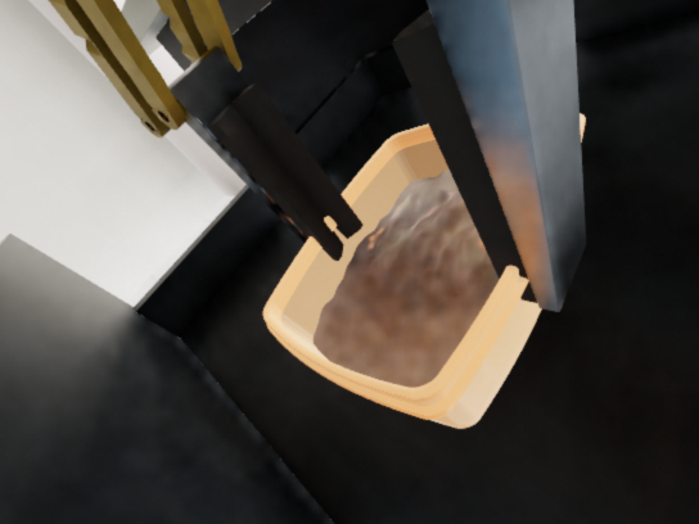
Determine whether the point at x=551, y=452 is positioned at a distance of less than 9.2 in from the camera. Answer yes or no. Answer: yes
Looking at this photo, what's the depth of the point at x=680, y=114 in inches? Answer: around 8.1 in
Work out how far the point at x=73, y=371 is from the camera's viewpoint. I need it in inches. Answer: around 5.0 in
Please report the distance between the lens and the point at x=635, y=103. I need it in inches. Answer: around 9.0 in
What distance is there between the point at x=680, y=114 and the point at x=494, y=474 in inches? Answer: around 9.1 in
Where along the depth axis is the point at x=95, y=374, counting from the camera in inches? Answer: around 5.4 in
